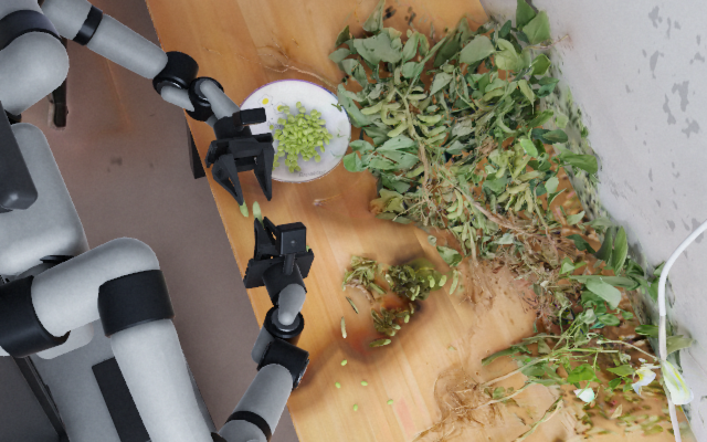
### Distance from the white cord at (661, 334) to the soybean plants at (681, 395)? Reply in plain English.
0.13 metres

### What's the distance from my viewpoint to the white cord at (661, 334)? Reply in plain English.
Roughly 1.71 metres.

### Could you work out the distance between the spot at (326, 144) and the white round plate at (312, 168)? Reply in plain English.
My estimate is 0.05 metres.

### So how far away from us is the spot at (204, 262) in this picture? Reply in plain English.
The depth is 2.76 metres.

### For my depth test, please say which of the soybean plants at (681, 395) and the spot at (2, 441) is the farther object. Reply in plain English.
My answer is the spot at (2, 441).

